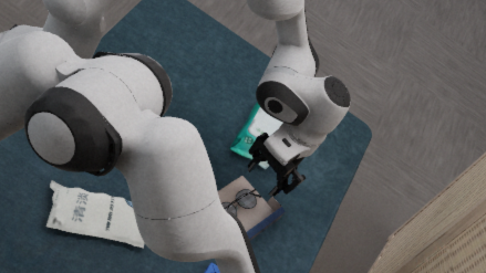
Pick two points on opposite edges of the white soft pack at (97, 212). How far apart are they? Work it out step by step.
True size ~ 8.8 cm
Edges: (92, 235), (102, 193)
Size in the image = sqrt((102 - 92)**2 + (235 - 193)**2) = 43 px
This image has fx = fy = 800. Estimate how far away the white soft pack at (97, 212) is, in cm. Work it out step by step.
Depth = focal length * true size / size in the image = 800 * 8.8 / 43 = 163.7 cm
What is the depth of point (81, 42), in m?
1.595
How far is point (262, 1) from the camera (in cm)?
140.8
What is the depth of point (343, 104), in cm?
157.0
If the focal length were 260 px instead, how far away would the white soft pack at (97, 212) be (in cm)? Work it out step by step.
Depth = focal length * true size / size in the image = 260 * 8.8 / 43 = 53.2 cm
